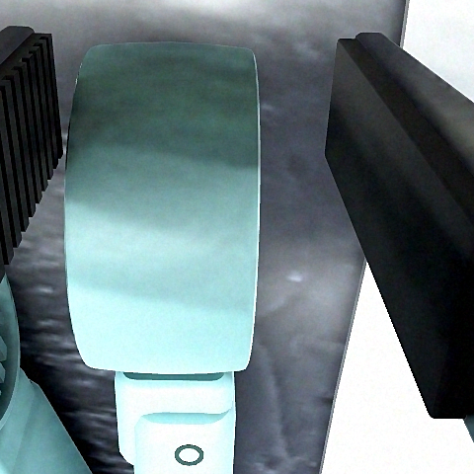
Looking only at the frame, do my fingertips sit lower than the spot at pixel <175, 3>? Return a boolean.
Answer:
true
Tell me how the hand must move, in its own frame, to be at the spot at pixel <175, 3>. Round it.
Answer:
0.01 m left, 0.01 m up and 0.05 m forward
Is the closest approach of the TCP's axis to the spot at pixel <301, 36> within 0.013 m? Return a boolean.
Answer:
false
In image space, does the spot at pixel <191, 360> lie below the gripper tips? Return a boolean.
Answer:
true
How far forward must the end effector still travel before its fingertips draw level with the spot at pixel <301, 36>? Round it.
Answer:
~0.05 m
